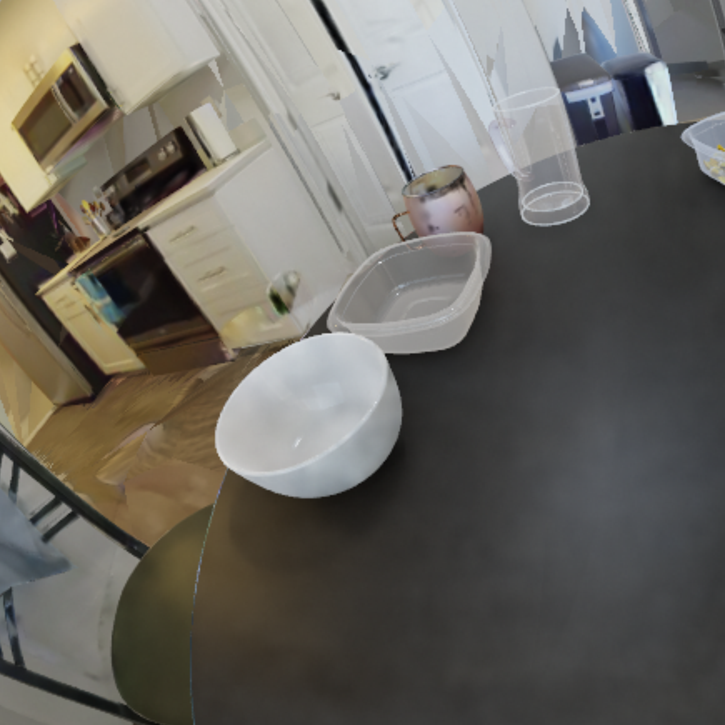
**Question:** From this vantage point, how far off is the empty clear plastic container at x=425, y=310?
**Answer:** 0.506 meters

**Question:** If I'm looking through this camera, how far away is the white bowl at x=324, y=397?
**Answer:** 0.436 meters

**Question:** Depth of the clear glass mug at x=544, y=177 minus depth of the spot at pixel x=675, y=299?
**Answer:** 0.137 meters

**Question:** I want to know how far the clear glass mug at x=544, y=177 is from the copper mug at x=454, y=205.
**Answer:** 0.120 meters

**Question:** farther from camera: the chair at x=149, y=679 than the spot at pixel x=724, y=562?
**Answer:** Yes

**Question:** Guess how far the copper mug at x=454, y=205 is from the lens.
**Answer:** 0.507 meters

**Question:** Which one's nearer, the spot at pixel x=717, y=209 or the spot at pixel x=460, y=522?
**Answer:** The spot at pixel x=460, y=522

